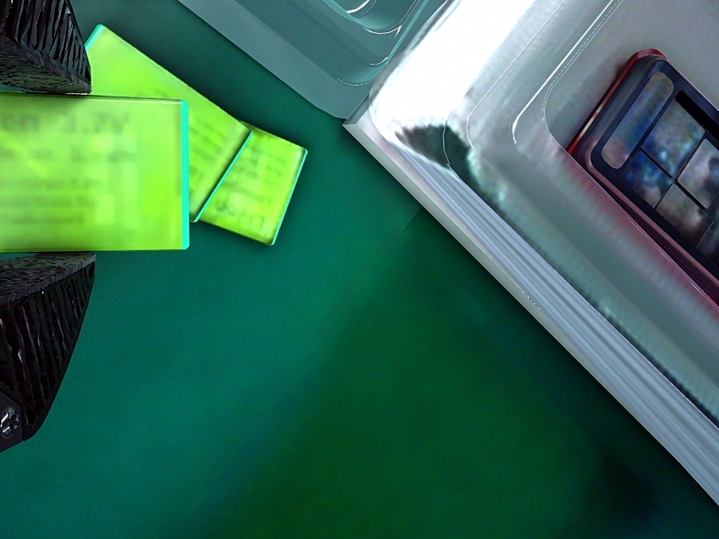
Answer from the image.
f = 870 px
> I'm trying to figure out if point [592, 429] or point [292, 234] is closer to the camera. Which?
point [292, 234]
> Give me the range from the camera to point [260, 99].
287 mm
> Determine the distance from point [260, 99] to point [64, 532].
155 mm
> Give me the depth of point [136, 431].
285 mm
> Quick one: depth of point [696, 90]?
275 mm
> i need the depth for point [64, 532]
280 mm
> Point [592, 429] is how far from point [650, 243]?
119 mm
